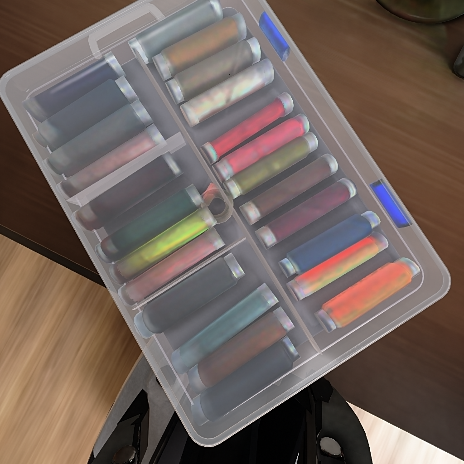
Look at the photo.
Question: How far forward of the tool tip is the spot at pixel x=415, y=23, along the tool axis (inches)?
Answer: 0.5 inches

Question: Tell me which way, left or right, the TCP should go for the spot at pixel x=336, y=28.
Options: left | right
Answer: right

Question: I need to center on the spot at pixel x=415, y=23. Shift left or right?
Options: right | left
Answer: right

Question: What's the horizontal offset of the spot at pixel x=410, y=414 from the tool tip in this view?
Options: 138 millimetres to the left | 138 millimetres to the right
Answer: 138 millimetres to the right

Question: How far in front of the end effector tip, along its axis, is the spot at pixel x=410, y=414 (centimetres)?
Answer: 1.4 centimetres

